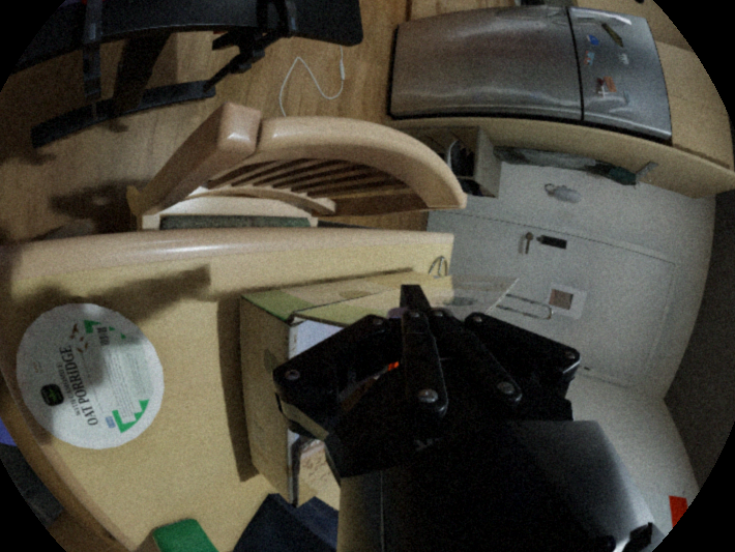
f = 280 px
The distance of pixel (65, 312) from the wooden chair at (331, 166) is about 336 mm.
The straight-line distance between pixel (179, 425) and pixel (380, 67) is 1928 mm.
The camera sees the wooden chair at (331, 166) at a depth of 348 mm.
